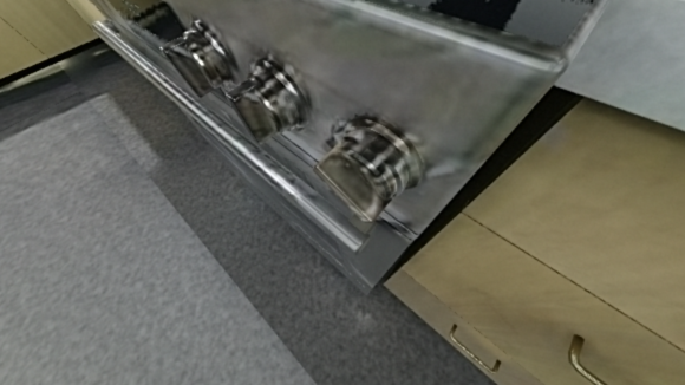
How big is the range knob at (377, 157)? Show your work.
Actual span: about 4.2 cm
Edges: (338, 195), (403, 133)
Apparent span = sqrt((403 - 338)^2 + (195 - 133)^2) = 90 px
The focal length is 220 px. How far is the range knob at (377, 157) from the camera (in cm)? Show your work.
Distance = focal length * actual span / apparent span = 220 * 4.2 / 90 = 10.3 cm
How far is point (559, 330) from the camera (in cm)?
24.6
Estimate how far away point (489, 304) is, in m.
0.318
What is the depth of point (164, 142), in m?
1.249
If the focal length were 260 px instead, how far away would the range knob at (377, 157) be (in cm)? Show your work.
Distance = focal length * actual span / apparent span = 260 * 4.2 / 90 = 12.1 cm
